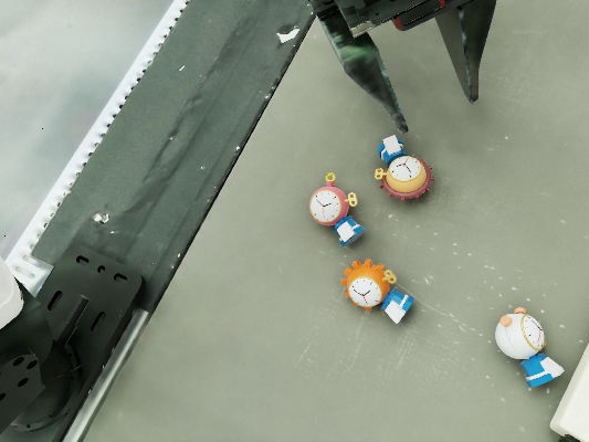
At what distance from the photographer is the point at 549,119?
1.535 ft

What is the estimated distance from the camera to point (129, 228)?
477mm

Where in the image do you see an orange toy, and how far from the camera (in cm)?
(375,288), 40.7 cm

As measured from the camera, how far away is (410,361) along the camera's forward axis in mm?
413

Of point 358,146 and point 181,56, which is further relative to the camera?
point 181,56

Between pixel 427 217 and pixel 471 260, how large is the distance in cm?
4.6

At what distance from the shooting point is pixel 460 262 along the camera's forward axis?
43.5cm

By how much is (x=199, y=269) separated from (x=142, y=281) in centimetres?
4.4

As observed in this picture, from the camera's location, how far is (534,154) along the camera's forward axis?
0.46 meters

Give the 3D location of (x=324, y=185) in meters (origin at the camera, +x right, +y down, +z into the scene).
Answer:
(0.024, -0.029, 0.472)

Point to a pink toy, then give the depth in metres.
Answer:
(336, 208), 0.434 metres

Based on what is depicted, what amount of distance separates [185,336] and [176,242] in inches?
2.94

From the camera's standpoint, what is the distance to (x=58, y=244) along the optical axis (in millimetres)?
472

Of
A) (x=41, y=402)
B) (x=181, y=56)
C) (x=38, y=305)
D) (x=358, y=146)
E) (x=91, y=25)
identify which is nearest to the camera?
(x=38, y=305)

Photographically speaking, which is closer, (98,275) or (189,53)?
(98,275)

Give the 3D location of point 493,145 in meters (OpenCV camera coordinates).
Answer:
(0.156, -0.059, 0.466)

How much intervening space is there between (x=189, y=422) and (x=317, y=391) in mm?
93

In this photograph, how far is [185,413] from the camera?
1.377 ft

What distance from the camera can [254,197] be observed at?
47.6 cm
